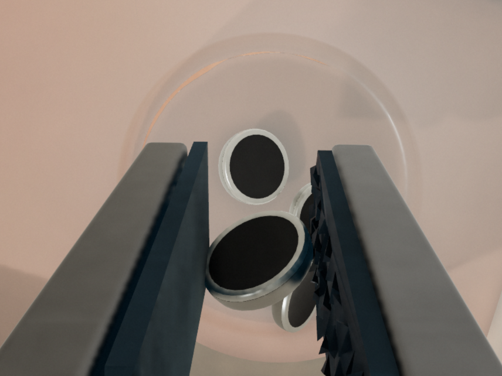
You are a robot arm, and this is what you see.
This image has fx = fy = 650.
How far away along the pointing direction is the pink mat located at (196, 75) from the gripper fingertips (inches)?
~2.3 inches

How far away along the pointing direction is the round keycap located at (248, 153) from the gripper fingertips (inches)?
~1.7 inches

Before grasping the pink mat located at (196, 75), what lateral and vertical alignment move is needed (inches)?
left: 0.6 inches, then up: 0.3 inches

